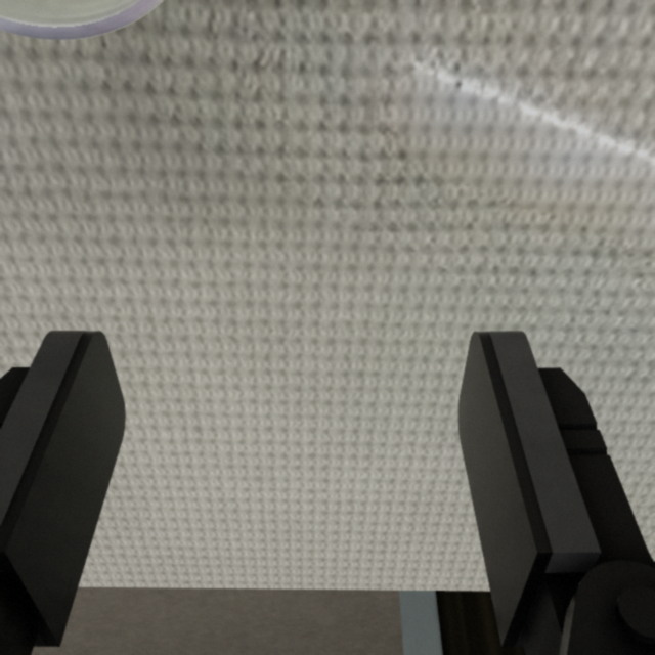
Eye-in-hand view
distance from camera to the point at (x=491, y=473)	9.0 centimeters
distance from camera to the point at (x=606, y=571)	6.8 centimeters
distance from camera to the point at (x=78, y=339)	9.5 centimeters
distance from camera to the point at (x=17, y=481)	7.7 centimeters
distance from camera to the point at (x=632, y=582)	6.7 centimeters
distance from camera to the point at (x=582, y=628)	6.4 centimeters
